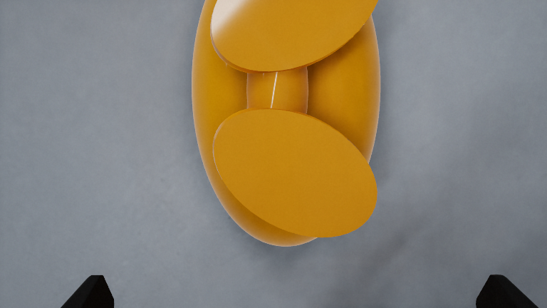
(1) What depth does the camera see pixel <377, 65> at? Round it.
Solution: 6 inches
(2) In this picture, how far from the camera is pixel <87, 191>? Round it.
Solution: 8 inches
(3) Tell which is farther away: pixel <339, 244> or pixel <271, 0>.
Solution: pixel <339, 244>
